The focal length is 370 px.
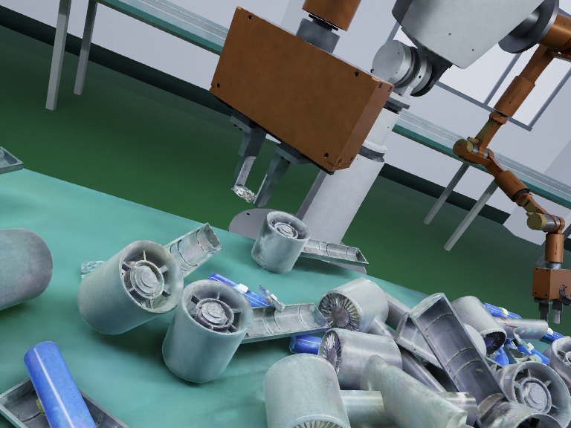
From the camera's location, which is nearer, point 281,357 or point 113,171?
point 281,357

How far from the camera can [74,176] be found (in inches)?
68.21

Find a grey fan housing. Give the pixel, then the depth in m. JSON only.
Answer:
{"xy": [277, 253], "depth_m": 0.403}

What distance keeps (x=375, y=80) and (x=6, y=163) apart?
324 mm

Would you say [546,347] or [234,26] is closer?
[234,26]

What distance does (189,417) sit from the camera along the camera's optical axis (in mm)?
245

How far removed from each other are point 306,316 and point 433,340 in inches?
4.56

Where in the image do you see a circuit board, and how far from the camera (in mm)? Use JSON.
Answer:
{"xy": [242, 192], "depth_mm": 384}

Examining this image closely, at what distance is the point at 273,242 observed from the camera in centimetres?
40.0

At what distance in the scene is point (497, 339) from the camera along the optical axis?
1.408ft

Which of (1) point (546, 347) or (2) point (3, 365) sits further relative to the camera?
(1) point (546, 347)

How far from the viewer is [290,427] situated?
0.217 metres

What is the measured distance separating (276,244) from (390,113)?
77.3 centimetres

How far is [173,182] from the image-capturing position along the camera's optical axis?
6.781 ft

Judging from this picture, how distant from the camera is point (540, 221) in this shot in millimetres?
1062

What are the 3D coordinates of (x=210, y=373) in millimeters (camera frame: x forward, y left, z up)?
(263, 53, -112)

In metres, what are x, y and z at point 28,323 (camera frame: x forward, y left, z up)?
(0.254, 0.174, -0.074)

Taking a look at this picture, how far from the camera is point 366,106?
0.300 m

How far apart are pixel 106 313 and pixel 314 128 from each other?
214mm
